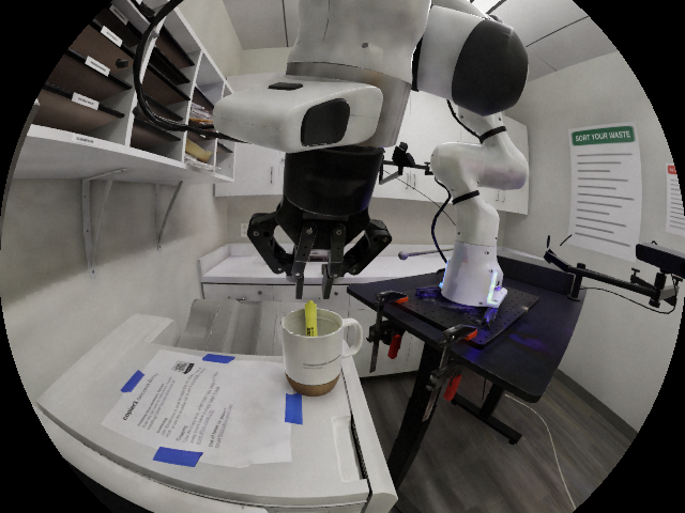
**Question:** Kindly provide the distance between the white paper at (231, 421) and point (172, 414). Give it in inches. Round it.
**Answer:** 4

**Question:** Kindly provide the distance between the white mug at (317, 354) and point (506, 336). Give it in inches. Round it.
**Answer:** 16

**Question:** Kindly provide the distance between point (466, 294) and point (153, 103). Give it in inches. Round it.
**Answer:** 34

**Question:** Kindly provide the distance between point (267, 367) and point (353, 45). Give it in inches. Round it.
**Answer:** 17

